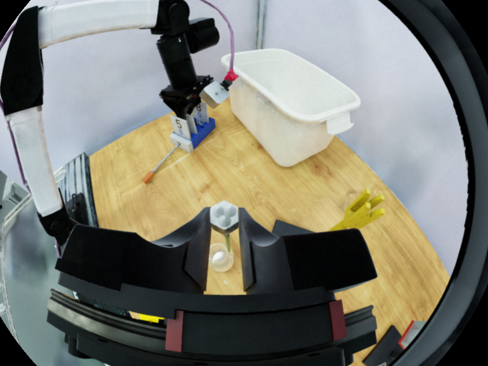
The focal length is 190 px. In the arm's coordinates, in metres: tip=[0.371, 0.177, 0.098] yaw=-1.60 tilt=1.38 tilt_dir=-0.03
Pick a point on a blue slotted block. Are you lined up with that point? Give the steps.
Blue slotted block: at (190, 144)
Where the gripper would land if it went straight down: (230, 249)
Gap right in the image ~ -0.102 m
Gap up in the image ~ 0.262 m
Image right, in the arm's axes = (cos(yaw), sin(yaw)) = (cos(-1.60), sin(-1.60)) = (-0.029, -1.000)
Image up, in the arm's axes = (-sin(yaw), cos(yaw)) = (1.000, -0.029)
Move = gap right * image right + gap up * image up = -0.102 * (-0.029, -1.000) + 0.262 * (1.000, -0.029) = (0.265, 0.094) m
Target = tip + move = (0.371, 0.177) + (0.265, 0.094) = (0.636, 0.271) m
Distance to move = sqrt(0.265**2 + 0.094**2) = 0.281 m
Lined up (within 0.02 m)? 0.281 >= 0.02, so no
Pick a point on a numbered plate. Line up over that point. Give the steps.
Numbered plate: at (185, 133)
Where the gripper would land if it went straight down: (230, 249)
Gap right in the image ~ -0.113 m
Gap up in the image ~ 0.280 m
Image right, in the arm's axes = (cos(yaw), sin(yaw)) = (cos(-1.60), sin(-1.60)) = (-0.029, -1.000)
Image up, in the arm's axes = (-sin(yaw), cos(yaw)) = (1.000, -0.029)
Move = gap right * image right + gap up * image up = -0.113 * (-0.029, -1.000) + 0.280 * (1.000, -0.029) = (0.283, 0.105) m
Target = tip + move = (0.371, 0.177) + (0.283, 0.105) = (0.654, 0.282) m
Distance to move = sqrt(0.283**2 + 0.105**2) = 0.302 m
Lined up already (within 0.02 m)? 0.302 >= 0.02, so no
